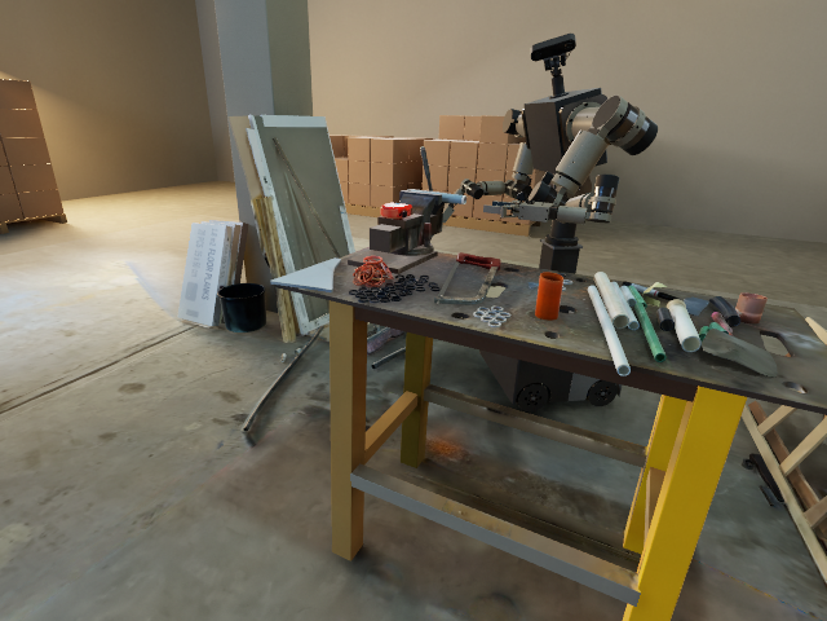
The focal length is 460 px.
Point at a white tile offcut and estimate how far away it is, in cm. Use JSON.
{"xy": [314, 280], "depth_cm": 114.9}
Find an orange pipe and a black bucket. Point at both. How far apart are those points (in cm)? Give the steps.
Orange pipe: at (549, 282), depth ≈ 94.4 cm
Black bucket: at (239, 309), depth ≈ 261.7 cm
Difference in the image plane ≈ 128.0 cm
Depth difference = 261.7 − 94.4 = 167.3 cm
Distance = √(difference in the image plane² + depth difference²) = √(128.0² + 167.3²) = 210.6 cm
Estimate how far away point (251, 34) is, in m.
2.370
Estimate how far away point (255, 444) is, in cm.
178.4
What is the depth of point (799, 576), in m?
1.303
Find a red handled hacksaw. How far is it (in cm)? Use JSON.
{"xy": [478, 261], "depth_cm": 134.7}
